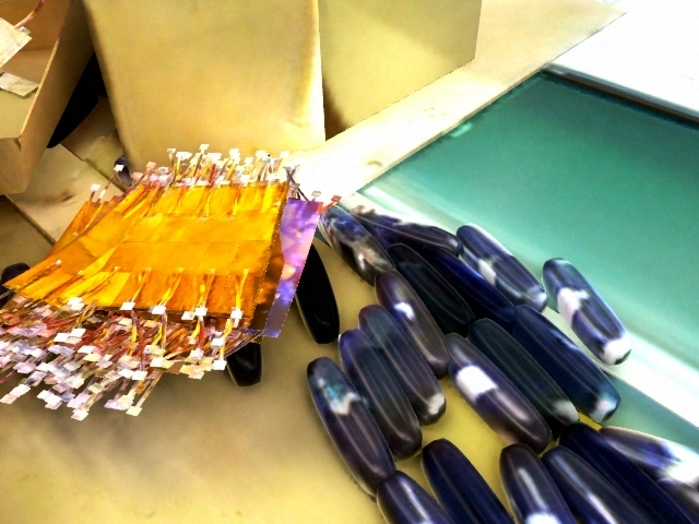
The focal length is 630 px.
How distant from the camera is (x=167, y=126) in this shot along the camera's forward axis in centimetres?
58.3

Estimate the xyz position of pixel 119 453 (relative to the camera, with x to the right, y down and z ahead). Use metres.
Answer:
(-0.153, 0.128, 0.422)

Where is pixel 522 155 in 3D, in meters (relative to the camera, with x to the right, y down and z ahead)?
(0.186, -0.114, 0.680)

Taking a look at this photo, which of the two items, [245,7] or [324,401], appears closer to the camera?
[324,401]

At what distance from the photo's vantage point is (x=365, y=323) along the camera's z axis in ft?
1.55

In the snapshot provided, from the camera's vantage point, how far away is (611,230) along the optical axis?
0.59m

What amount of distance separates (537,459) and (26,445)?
0.34 m

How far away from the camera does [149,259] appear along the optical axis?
451mm

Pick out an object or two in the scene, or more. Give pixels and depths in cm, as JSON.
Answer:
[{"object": "large orange cable sheet", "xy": [251, 219], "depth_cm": 47.3}]

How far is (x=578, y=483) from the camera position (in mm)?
381

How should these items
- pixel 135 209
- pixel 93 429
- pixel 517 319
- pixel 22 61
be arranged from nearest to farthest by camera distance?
pixel 93 429, pixel 517 319, pixel 135 209, pixel 22 61

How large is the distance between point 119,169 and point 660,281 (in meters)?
0.49

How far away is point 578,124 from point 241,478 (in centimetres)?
54.4

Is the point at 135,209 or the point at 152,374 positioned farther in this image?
the point at 135,209

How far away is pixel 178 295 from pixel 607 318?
31.0 centimetres

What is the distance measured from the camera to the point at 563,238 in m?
0.58

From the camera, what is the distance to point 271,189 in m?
0.50

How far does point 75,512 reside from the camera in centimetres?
39.3
